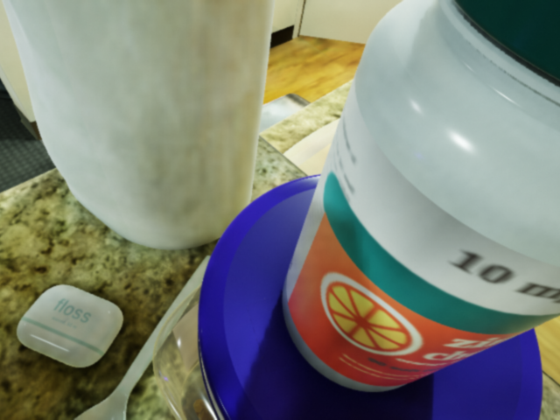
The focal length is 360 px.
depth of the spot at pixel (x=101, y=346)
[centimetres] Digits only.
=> 24.2
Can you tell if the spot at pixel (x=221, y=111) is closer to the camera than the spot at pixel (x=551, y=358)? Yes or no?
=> yes
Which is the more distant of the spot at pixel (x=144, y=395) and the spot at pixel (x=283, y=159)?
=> spot at pixel (x=283, y=159)
